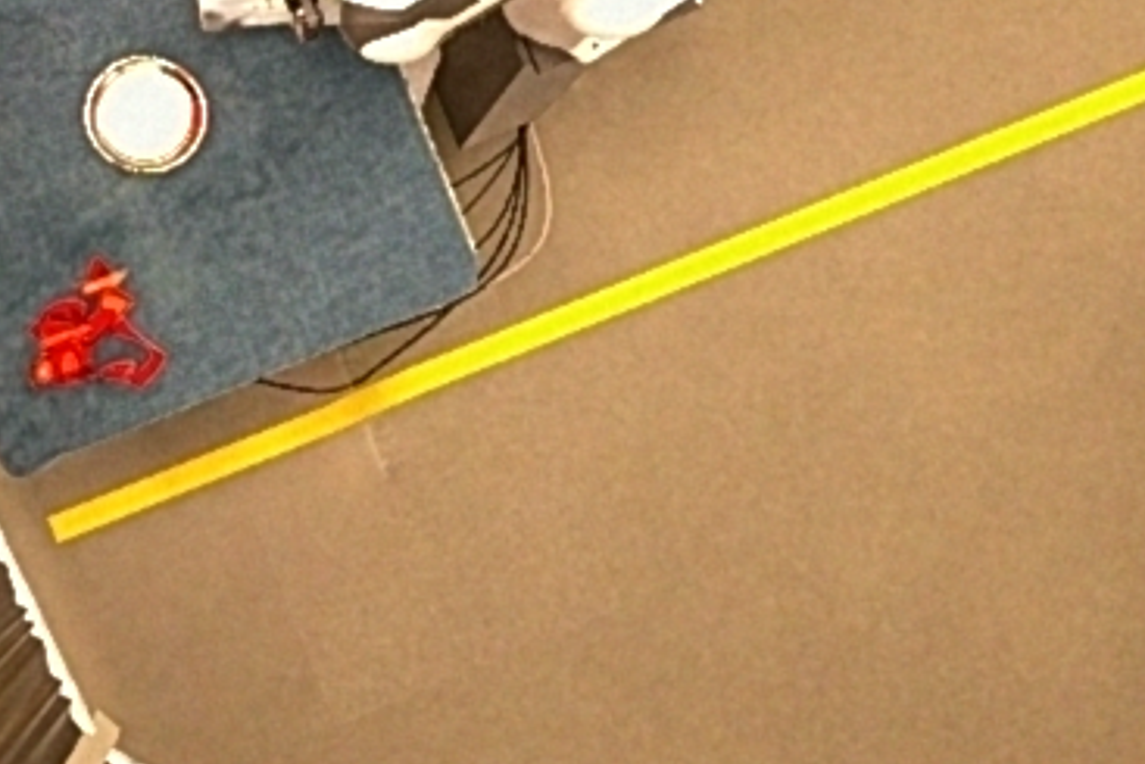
What's the distance to the red ribbon seen at column 63, row 350 from the camera position?
=> 5.7 feet
What's the distance to the silver metal plate seen at column 157, row 95 from the camera position?
=> 5.9 feet
Would the silver metal plate seen at column 157, row 95 go between two walls 1.1 feet apart? Reply YES or NO.
=> YES
Estimate how far the red ribbon seen at column 63, row 350 lies from the silver metal plate seen at column 157, row 95 in the physical scene.
=> 1.0 feet
